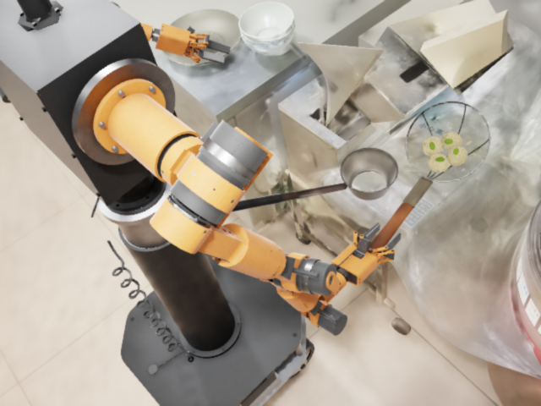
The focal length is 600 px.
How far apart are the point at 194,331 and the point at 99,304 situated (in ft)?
2.84

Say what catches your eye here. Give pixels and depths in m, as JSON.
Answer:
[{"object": "white bowl", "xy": [264, 20], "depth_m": 1.893}, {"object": "long handled ladle", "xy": [369, 163], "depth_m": 1.707}, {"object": "wire mesh strainer", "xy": [469, 130], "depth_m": 1.668}]

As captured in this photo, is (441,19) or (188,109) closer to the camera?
(441,19)

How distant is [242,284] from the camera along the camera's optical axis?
1882 millimetres

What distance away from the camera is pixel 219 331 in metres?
1.69

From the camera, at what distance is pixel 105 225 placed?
101.83 inches

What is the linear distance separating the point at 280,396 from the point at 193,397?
1.483 ft

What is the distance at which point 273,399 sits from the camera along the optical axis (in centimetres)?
205.2

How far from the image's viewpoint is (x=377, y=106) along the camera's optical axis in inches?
59.08

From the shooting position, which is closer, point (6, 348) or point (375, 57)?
point (375, 57)

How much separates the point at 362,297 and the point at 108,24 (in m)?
1.59

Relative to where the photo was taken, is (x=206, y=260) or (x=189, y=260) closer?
(x=189, y=260)

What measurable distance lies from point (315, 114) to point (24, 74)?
99.4 centimetres

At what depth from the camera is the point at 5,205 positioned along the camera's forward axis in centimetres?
273.4

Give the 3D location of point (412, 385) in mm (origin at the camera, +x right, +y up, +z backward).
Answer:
(474, -610, -2014)

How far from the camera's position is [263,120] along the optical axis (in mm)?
1936

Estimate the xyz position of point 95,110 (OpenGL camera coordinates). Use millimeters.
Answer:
(-243, 129, -836)

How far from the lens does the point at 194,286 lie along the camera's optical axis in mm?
1467
